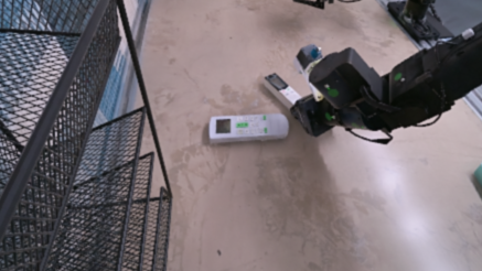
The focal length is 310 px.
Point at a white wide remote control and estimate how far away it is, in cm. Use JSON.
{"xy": [242, 132], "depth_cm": 55.3}
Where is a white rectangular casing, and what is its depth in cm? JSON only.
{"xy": [282, 89], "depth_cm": 63.3}
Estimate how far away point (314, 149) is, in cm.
56.1
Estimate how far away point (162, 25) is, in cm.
81.3
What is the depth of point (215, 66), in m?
0.709
